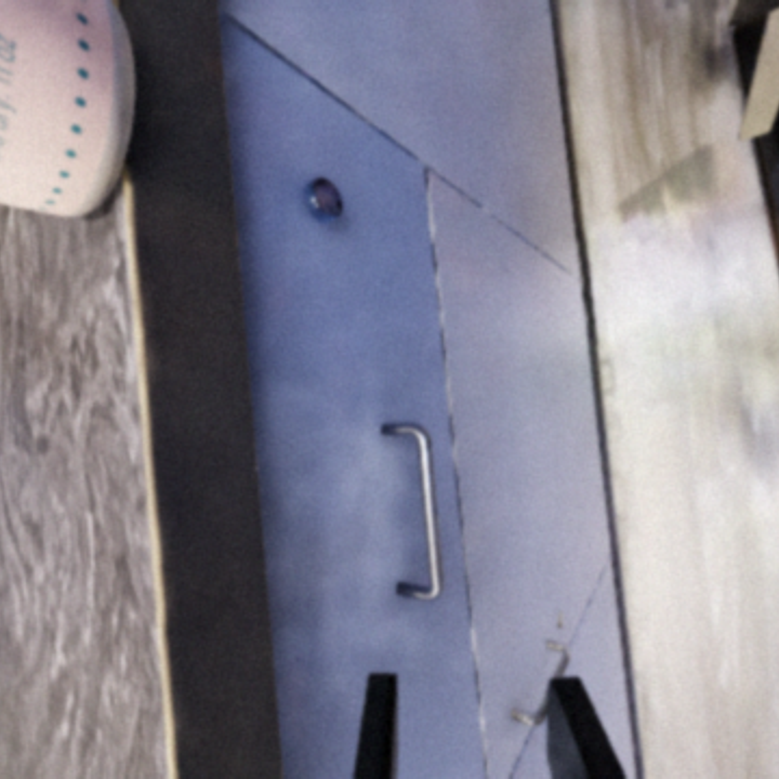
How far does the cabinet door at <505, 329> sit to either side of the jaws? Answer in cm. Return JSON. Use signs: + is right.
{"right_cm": 7.6}

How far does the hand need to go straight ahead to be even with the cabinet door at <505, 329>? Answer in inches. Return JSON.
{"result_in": 13.1}

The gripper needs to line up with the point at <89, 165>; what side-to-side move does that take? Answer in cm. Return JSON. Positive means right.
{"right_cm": -10.8}

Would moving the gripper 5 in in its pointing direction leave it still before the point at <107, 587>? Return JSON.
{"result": false}

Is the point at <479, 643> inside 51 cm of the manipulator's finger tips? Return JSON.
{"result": true}

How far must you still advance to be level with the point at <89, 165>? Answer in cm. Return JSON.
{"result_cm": 4.2}

